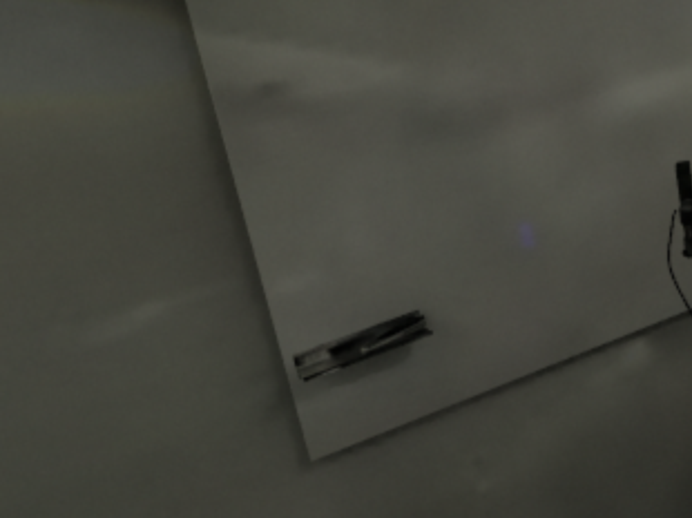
<question>Need the camera-distance difference: the spot at pixel (x=590, y=342) minus the spot at pixel (x=393, y=144).</question>
<answer>1.0 feet, approximately.</answer>
<question>The spot at pixel (x=485, y=242) is how far from the camera?</question>
<answer>It's 6.8 feet away.</answer>
<question>Distance of the spot at pixel (x=559, y=438) from the lens?</question>
<answer>7.5 feet, roughly.</answer>
